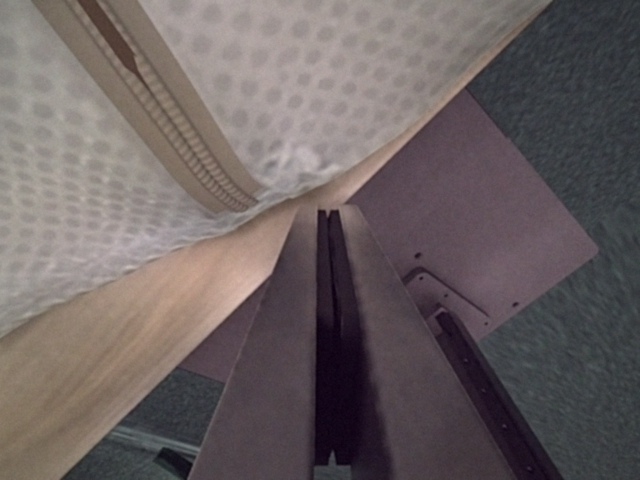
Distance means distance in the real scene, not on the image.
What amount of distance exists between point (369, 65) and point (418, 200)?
1.338 feet

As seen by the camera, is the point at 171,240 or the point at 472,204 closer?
the point at 171,240

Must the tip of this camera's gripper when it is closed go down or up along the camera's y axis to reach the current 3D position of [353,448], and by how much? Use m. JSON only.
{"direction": "down", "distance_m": 0.022}

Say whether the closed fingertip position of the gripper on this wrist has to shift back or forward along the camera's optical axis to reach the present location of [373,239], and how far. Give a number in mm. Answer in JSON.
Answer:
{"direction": "back", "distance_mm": 24}

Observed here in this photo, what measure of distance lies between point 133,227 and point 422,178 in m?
0.403

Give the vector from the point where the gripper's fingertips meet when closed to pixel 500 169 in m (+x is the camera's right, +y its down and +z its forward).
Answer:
(0.220, -0.091, 0.360)

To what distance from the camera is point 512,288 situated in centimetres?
57.3

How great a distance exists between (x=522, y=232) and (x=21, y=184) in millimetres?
560

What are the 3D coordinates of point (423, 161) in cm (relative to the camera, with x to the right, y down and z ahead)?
(12.1, -9.2, 42.2)

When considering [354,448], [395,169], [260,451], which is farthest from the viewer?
[395,169]

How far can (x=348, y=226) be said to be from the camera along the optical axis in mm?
67

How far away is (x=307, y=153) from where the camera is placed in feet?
0.220

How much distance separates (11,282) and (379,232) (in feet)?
1.373

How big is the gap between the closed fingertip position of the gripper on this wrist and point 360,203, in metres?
0.362

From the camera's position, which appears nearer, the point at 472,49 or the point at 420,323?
the point at 420,323

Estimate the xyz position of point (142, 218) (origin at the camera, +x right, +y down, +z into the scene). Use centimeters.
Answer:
(-3.4, -0.4, 7.0)

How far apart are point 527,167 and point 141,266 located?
0.483m

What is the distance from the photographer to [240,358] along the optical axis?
33 millimetres

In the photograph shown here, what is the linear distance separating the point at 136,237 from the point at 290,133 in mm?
39

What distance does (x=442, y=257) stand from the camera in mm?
511

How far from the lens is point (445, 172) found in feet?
1.428

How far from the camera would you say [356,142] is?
0.228ft

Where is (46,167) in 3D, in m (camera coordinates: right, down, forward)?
(-0.045, -0.012, 0.059)

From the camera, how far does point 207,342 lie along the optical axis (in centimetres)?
53.2

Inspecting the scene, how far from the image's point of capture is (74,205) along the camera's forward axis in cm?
6.8

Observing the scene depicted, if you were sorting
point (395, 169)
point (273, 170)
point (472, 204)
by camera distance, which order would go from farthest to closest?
point (472, 204)
point (395, 169)
point (273, 170)

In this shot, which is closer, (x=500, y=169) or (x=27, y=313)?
(x=27, y=313)
